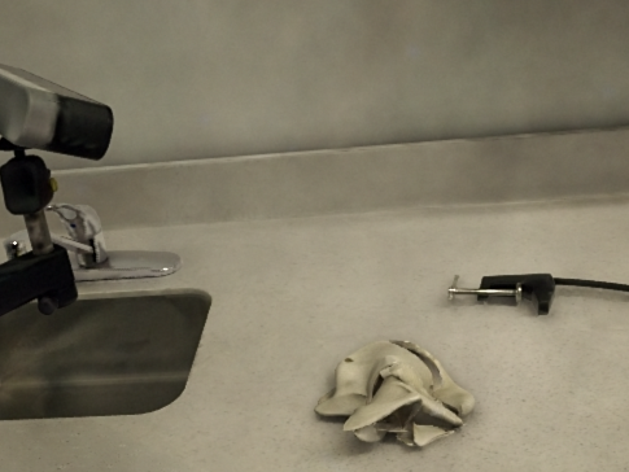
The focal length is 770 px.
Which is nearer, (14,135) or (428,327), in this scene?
(14,135)

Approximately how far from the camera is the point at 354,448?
0.713m

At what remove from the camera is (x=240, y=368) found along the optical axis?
84.5 centimetres

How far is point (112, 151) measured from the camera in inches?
46.51

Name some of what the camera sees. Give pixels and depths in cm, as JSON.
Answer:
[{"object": "tap", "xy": [96, 245], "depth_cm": 106.1}, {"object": "black gooseneck clamp", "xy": [538, 295], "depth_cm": 88.6}, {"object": "crumpled white cloth", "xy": [400, 387], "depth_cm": 70.3}, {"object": "faucet base plate", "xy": [118, 266], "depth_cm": 106.3}]

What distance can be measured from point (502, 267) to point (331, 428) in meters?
0.371

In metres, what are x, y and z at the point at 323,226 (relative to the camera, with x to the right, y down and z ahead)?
(0.013, -0.014, 1.161)

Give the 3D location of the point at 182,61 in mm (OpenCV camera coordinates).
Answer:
(-192, -252, 1117)

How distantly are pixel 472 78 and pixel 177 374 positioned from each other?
1.961ft

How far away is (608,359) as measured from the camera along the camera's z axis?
801mm

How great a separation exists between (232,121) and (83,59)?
9.17 inches

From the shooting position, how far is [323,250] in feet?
3.565

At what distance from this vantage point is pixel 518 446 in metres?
0.696

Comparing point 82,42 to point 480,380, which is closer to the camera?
point 480,380

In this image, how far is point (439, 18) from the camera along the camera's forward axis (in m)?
1.076

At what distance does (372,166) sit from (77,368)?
0.528 m

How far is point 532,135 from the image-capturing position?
1.133 meters

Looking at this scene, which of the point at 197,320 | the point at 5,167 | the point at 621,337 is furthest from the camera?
the point at 197,320
